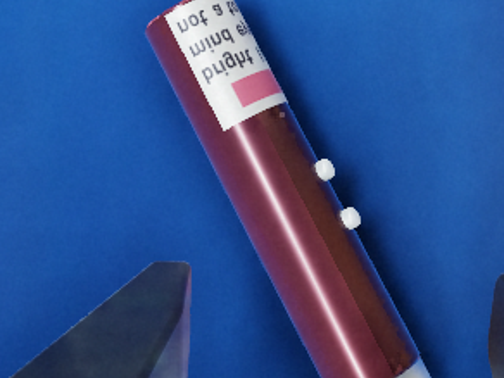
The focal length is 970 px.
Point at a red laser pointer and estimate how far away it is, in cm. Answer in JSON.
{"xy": [245, 140], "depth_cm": 12.3}
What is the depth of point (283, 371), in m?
0.131
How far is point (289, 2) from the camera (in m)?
0.140
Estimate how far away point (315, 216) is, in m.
0.122
